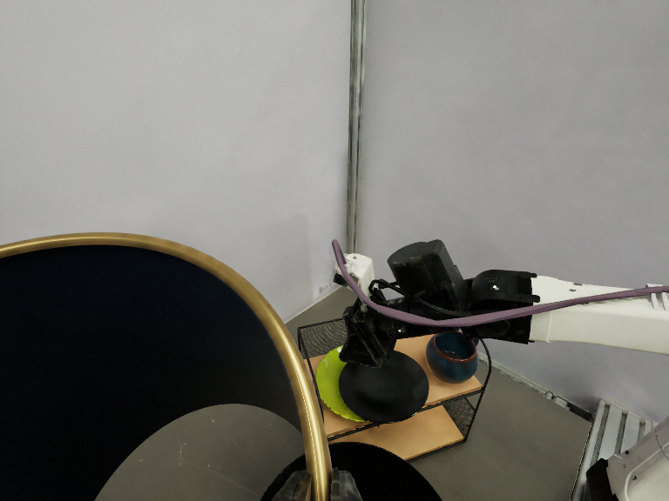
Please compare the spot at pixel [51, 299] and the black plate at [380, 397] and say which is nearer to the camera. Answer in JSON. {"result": "spot at pixel [51, 299]"}
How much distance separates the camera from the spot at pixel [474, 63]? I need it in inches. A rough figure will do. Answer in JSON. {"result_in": 27}
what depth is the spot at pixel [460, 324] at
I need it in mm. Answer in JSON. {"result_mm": 336}
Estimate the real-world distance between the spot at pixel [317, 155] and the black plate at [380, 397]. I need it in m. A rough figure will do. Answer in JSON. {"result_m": 0.60}
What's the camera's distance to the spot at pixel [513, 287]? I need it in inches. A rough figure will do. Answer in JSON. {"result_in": 15}
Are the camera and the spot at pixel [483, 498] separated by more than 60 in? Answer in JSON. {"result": false}
